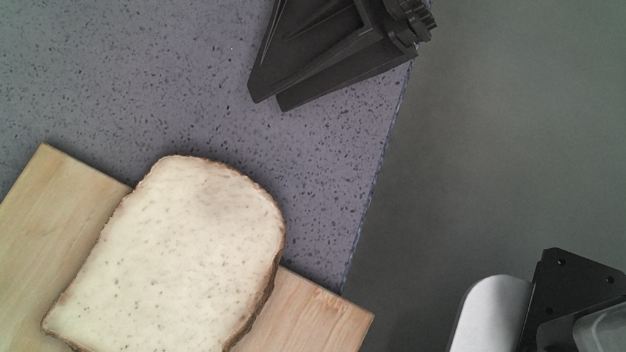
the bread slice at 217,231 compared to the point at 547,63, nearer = bread slice at 217,231
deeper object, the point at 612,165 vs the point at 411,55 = point at 612,165
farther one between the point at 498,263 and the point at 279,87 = point at 498,263
